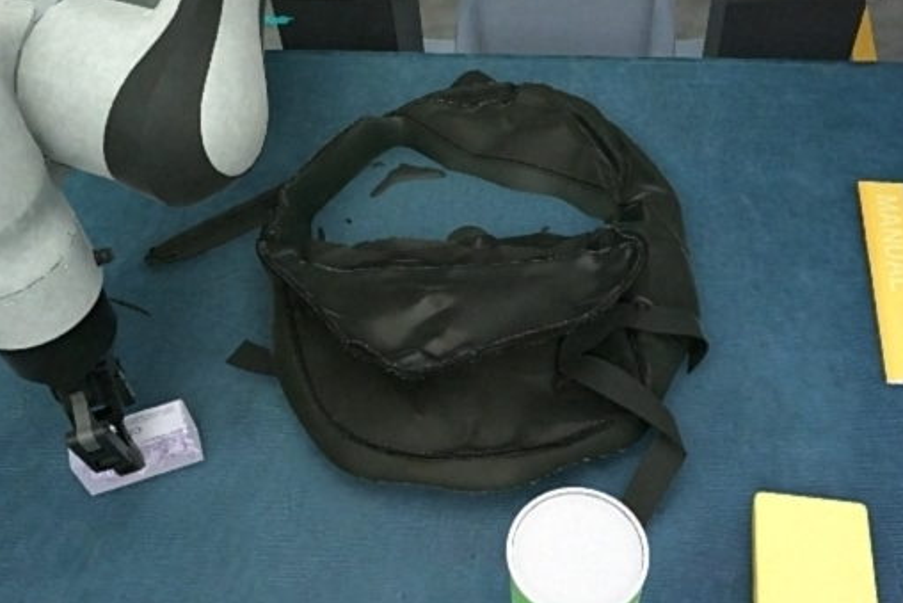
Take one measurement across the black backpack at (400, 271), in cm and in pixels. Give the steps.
Actual size ≈ 46.7 cm
Edges: (179, 232), (700, 324)
Apparent size = √((700 − 179)² + (324 − 232)²) = 529 px
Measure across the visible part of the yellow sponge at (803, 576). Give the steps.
Actual size ≈ 7.6 cm
Edges: (753, 578), (874, 575)
Apparent size = √((874 − 753)² + (578 − 575)²) = 121 px
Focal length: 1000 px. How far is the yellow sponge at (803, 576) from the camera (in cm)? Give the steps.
Distance = focal length × actual size / apparent size = 1000 × 7.6 / 121 = 62.8 cm
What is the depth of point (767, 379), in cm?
76.9
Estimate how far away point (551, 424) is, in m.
0.728
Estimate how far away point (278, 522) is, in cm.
73.5
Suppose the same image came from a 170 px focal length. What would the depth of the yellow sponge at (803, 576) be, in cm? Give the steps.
Distance = focal length × actual size / apparent size = 170 × 7.6 / 121 = 10.7 cm
